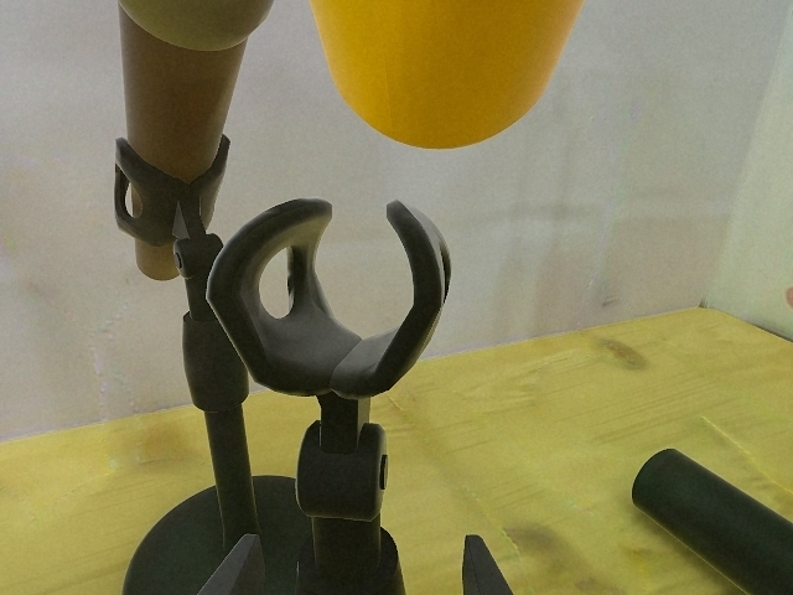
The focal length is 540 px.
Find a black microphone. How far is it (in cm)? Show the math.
Pixel: (730, 523)
Edges: (700, 557), (742, 490)
Size in pixels = √((742 − 700)² + (557 − 490)²) = 79 px
True size ≈ 3.9 cm
Depth = focal length × true size / size in pixels = 540 × 3.9 / 79 = 26.7 cm
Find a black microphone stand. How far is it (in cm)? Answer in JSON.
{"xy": [330, 482], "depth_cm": 8.9}
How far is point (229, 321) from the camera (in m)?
0.075
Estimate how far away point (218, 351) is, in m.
0.207
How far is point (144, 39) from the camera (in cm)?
13.7
